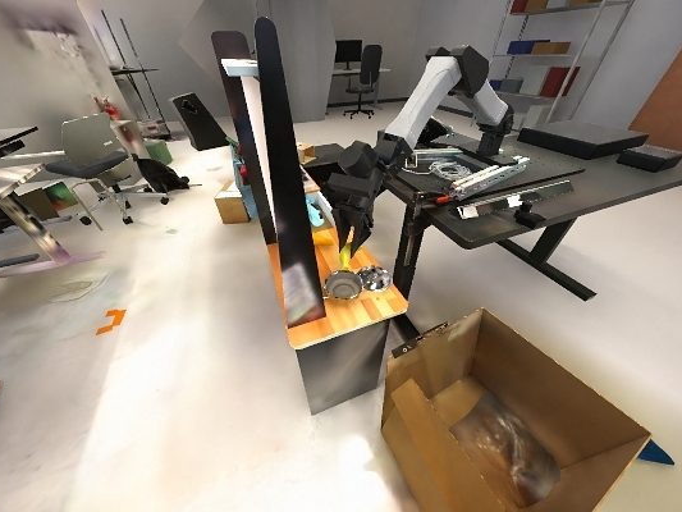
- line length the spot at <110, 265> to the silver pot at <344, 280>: 1784 mm
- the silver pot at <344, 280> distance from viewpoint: 656 mm
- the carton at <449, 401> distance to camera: 955 mm
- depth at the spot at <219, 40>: 466 mm
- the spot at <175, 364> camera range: 1065 mm
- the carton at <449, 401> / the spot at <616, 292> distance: 1217 mm
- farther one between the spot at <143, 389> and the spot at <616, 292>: The spot at <616, 292>
